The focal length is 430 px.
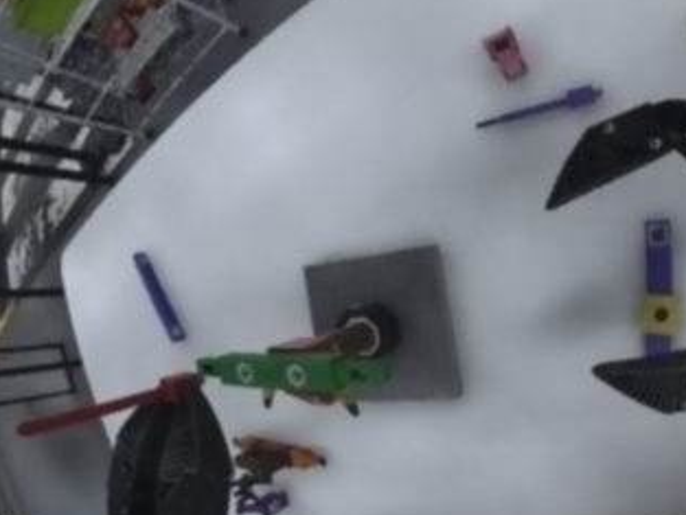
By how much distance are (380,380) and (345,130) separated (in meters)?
0.24

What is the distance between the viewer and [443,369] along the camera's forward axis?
0.33 m

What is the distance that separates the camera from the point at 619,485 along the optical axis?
0.876ft

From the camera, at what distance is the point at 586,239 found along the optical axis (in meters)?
0.28

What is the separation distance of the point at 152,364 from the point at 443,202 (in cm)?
45.8

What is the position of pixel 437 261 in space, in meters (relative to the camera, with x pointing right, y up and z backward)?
(0.072, -0.004, -0.327)

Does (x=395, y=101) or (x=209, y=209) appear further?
(x=209, y=209)

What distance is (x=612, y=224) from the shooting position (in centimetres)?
26.6

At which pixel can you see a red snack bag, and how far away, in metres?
(119, 29), 1.274 metres

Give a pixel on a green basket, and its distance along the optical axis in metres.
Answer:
(36,3), 0.982 metres

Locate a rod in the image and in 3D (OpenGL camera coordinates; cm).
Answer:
(169, 393), at (-9.2, -7.3, -21.1)

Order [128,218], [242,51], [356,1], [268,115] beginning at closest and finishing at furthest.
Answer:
1. [356,1]
2. [268,115]
3. [128,218]
4. [242,51]

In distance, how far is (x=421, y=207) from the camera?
343 mm

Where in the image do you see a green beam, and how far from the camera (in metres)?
[303, 367], 0.229 metres

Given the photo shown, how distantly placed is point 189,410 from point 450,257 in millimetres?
222

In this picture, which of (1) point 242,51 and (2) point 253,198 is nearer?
(2) point 253,198

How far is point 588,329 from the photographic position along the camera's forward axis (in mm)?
279

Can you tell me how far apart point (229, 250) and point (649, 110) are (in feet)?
1.34

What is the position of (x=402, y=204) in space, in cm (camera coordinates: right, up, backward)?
(4.9, 4.3, -35.2)

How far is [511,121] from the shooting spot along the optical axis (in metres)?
0.30

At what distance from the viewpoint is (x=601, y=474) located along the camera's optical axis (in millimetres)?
275
